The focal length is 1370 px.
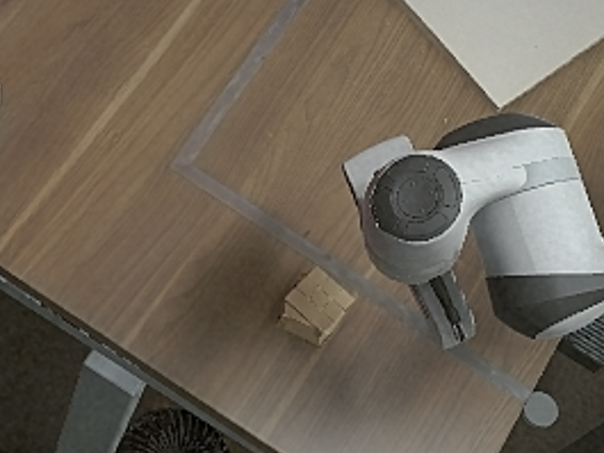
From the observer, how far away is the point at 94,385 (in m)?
1.486

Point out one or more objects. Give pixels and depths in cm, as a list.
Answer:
- beige cube (311, 324): 142.8 cm

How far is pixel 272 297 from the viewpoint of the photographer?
1.487 m

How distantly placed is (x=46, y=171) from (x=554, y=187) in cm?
61.0

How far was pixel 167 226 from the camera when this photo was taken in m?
1.492

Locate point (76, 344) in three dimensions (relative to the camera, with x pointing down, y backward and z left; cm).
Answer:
(20.3, -232.2, 38.8)

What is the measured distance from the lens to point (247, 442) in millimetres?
1445

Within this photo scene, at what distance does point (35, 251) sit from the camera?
4.721ft

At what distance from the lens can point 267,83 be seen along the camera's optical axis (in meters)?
1.605

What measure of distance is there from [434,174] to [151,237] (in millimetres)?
487

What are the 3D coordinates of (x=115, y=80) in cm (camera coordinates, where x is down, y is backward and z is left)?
(-16.6, -155.5, 21.3)

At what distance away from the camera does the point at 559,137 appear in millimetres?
1128

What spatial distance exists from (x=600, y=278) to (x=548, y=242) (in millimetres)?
49

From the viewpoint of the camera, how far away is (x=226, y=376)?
1433mm
